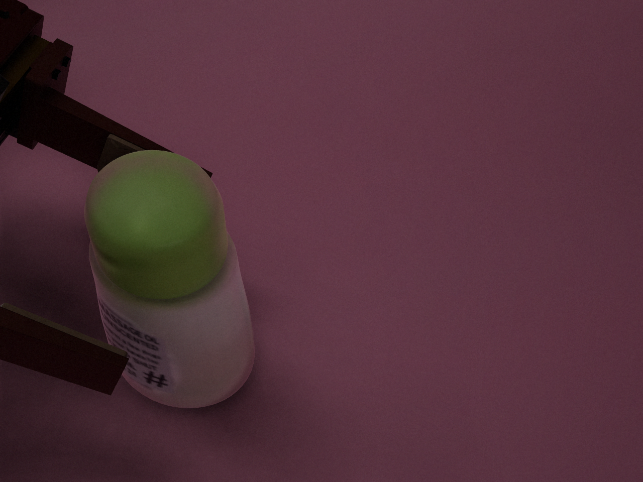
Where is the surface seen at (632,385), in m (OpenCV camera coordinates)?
(0.126, 0.059, 0.275)

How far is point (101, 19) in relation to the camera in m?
0.429

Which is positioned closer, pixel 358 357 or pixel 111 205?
pixel 111 205

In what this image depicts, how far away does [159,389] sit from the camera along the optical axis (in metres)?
0.244

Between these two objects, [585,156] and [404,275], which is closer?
[404,275]

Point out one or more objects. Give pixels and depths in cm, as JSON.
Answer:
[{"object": "small translucent bottle", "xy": [180, 359], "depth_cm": 22.7}]

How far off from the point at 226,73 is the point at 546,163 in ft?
0.618

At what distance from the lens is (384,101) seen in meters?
0.388

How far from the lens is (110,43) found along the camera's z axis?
41.2cm

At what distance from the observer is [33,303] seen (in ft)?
0.942

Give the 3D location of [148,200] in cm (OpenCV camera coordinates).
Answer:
(-5.0, -1.2, 19.4)

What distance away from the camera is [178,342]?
0.221 m

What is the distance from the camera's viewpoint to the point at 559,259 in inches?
12.48

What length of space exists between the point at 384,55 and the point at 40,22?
22.1 centimetres

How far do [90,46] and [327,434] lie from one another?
284 mm

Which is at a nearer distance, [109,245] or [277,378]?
[109,245]

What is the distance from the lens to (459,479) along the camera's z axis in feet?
0.808

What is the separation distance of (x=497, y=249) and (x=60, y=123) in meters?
0.198
